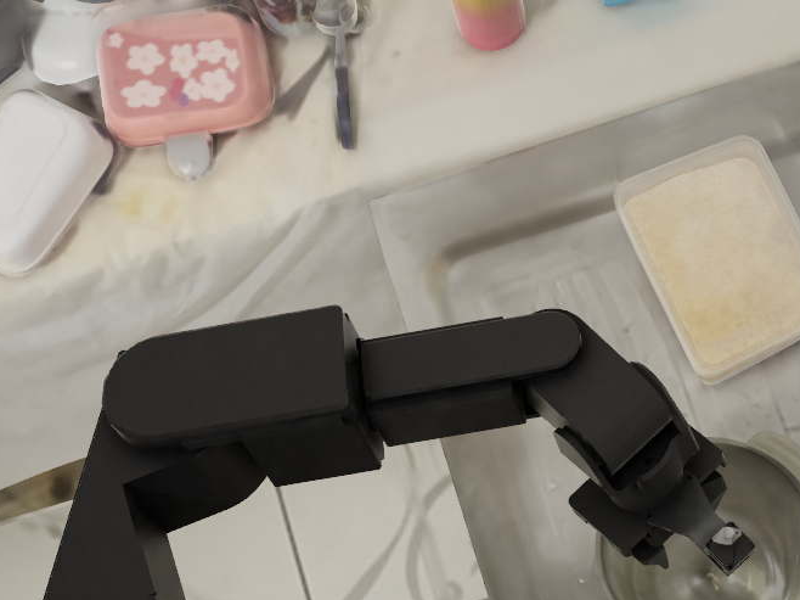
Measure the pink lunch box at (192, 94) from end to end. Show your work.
Physical size: about 18.0 cm
Edges: (104, 110), (273, 81)
Size in pixels = sqrt((273 - 104)^2 + (110 - 81)^2) = 171 px
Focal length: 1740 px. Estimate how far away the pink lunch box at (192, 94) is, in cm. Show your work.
Distance = focal length * physical size / size in pixels = 1740 * 18.0 / 171 = 183.2 cm
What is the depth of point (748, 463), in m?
1.473
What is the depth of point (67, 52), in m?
1.902
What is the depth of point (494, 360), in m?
1.159
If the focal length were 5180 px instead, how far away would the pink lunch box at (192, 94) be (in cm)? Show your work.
Distance = focal length * physical size / size in pixels = 5180 * 18.0 / 171 = 545.3 cm
